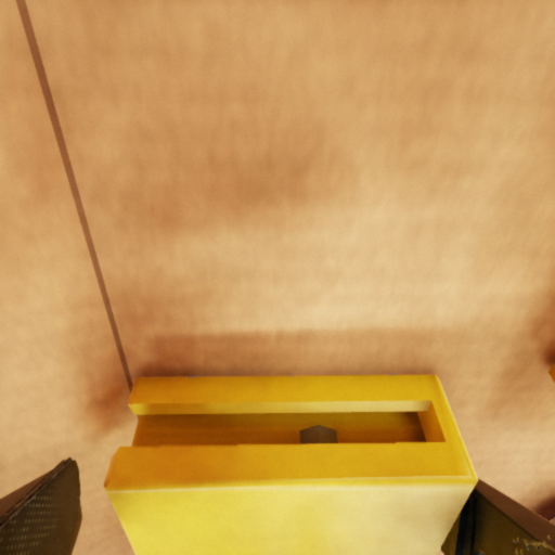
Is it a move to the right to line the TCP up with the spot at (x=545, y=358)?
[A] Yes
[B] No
[A]
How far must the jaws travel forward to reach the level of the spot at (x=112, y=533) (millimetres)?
22 mm.
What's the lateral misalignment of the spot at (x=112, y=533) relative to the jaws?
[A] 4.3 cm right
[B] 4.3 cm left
[B]
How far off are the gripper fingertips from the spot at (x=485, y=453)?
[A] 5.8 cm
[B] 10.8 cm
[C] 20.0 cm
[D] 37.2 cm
[A]
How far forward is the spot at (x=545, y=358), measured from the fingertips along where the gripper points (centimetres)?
0.7 cm.
